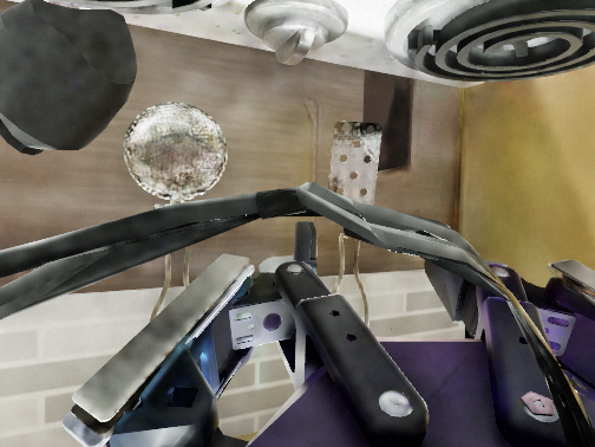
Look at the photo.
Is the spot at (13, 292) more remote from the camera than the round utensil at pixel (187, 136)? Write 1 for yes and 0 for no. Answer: 0
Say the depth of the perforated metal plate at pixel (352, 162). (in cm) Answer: 22.6 cm, roughly.
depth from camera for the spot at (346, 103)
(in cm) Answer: About 29.3 cm from the camera.
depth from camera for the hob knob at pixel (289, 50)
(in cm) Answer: Around 21.5 cm.
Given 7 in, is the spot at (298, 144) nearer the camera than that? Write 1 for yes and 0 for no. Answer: 0
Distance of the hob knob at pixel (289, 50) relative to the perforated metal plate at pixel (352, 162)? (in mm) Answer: I get 67 mm.
